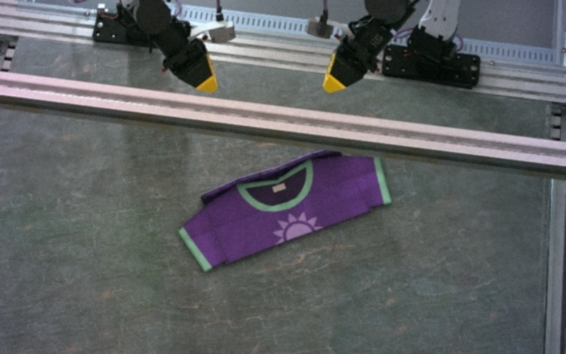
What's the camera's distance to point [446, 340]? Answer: That's 218 centimetres.
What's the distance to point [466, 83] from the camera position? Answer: About 244 centimetres.
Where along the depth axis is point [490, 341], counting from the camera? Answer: About 218 centimetres from the camera.
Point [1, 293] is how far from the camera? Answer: Maybe 222 centimetres.
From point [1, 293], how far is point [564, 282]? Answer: Estimated: 107 centimetres.
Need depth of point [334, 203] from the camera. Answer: 231 centimetres or so.
